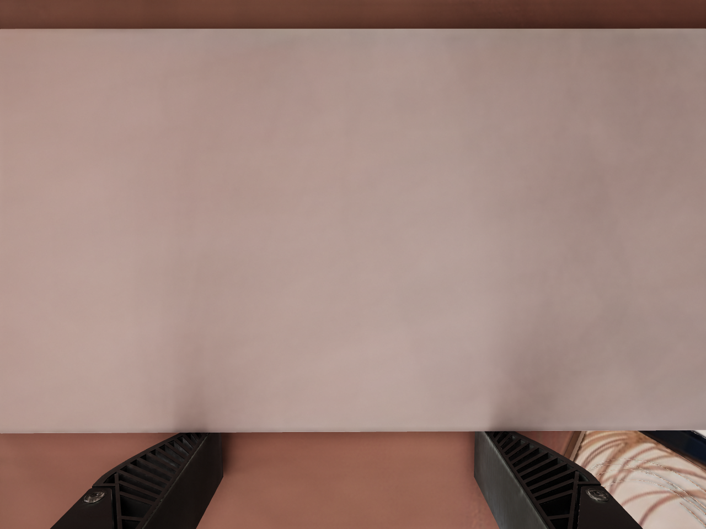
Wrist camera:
Question: How far from the camera would you say the spot at [202, 185] is?
1) 0.244m
2) 0.140m
3) 0.747m
4) 0.427m
Answer: 2

Question: I want to know how far the spot at [692, 73] is from the spot at [664, 53]. Give it in metres.
Answer: 0.012m

Question: Quick one: depth of the spot at [496, 248]?
1) 0.440m
2) 0.141m
3) 0.206m
4) 0.302m
Answer: 2

Question: What distance is there between the spot at [496, 248] and the spot at [202, 185]?
1) 0.016m
2) 0.058m
3) 0.031m
4) 0.109m
Answer: 4

Question: does the spot at [664, 53] sit further than 0.34m away from the lens
1) No
2) Yes
Answer: 1

Question: Tell me the distance from the viewpoint to the spot at [559, 300].
1) 0.143m
2) 0.075m
3) 0.271m
4) 0.513m
Answer: 1

Question: Depth to the spot at [102, 227], please.
1) 0.140m
2) 0.066m
3) 0.204m
4) 0.097m
Answer: 1

